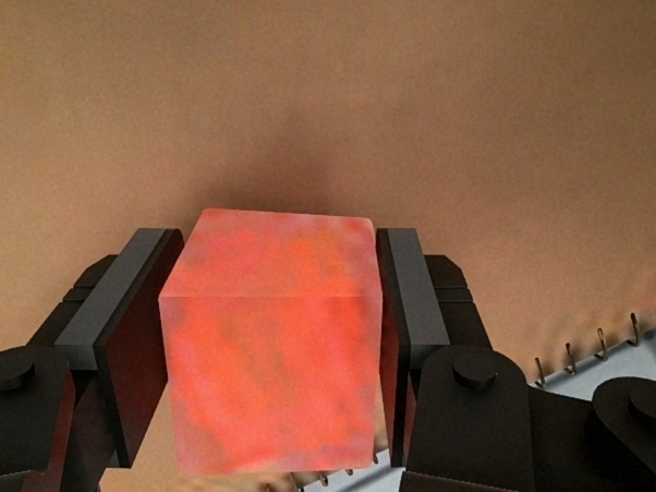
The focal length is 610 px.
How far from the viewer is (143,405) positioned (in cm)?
9.2

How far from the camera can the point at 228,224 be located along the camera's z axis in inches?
4.61

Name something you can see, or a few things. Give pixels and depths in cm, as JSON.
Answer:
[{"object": "orange block", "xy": [314, 351], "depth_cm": 10.3}]

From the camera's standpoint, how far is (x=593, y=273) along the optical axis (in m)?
0.143

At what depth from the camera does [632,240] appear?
139 millimetres

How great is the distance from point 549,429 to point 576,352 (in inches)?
3.64

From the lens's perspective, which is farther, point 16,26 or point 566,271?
point 566,271

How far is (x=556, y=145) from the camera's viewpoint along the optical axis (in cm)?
12.9

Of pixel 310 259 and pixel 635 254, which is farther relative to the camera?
pixel 635 254

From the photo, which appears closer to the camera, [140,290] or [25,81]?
[140,290]

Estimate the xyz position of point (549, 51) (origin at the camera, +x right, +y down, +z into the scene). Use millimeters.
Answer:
(44, -38, 120)

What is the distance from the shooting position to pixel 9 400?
67 mm

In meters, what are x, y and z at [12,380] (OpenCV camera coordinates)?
(-0.035, 0.015, 0.068)

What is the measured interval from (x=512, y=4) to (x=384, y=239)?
0.053m

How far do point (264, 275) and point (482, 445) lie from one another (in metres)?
0.052

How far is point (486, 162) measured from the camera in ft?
0.428

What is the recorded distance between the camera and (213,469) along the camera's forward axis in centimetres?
11.4

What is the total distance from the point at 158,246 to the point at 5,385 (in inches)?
1.48
